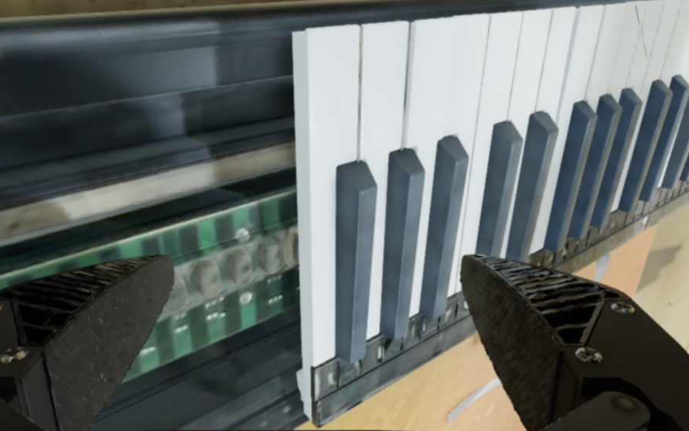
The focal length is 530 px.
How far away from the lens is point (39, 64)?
6.15 inches

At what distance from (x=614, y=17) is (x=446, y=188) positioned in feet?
0.480

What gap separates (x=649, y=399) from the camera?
8.9cm

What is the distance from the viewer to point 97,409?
12.2 centimetres

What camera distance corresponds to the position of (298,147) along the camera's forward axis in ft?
0.637

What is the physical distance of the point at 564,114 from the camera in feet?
0.956

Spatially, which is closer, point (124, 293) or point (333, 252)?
point (124, 293)

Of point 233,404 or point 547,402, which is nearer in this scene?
point 547,402

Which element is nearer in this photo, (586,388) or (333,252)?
(586,388)

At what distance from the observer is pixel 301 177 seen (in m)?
0.198

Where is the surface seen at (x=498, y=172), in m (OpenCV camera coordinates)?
(0.076, -0.021, 0.261)

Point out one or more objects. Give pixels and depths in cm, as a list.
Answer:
- thin grey strip [468, 401]: 49.9 cm
- piano key block [449, 131]: 23.4 cm

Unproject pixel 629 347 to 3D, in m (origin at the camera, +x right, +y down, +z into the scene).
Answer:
(0.056, 0.026, 0.103)

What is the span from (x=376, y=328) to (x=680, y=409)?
0.172 meters

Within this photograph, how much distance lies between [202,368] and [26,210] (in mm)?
111

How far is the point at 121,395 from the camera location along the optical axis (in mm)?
226

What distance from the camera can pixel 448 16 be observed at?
25.3 cm

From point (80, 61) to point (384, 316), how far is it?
16.4cm
